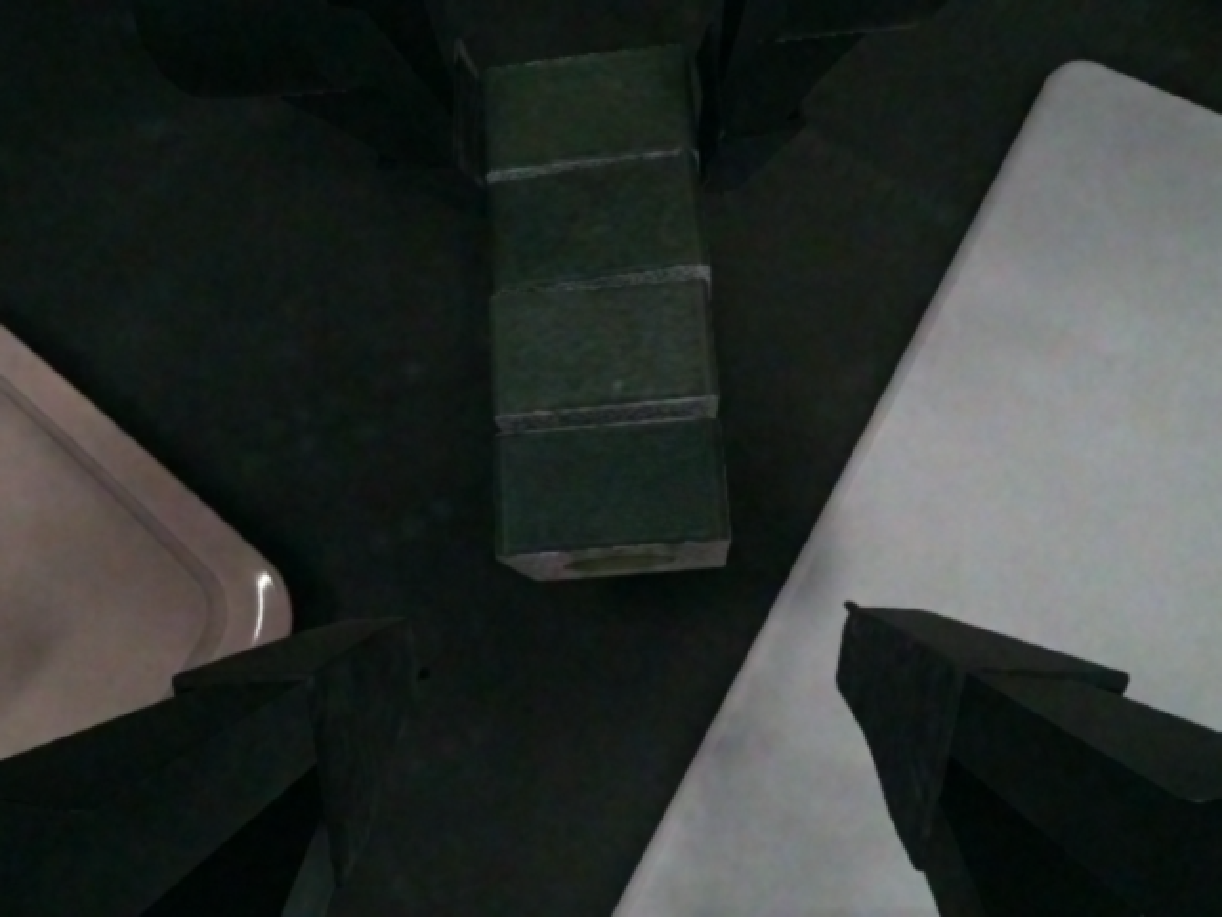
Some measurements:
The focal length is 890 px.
Input: Depth estimate for the green sushi slice at (600, 113), please. Reply in plain English.
Output: The image puts the green sushi slice at (600, 113) at a depth of 15.4 cm.
Input: Tell me the actual length of the green sushi slice at (600, 113). Reply in plain English.
Output: Taking its longest dimension, the green sushi slice at (600, 113) measures about 3.7 cm.
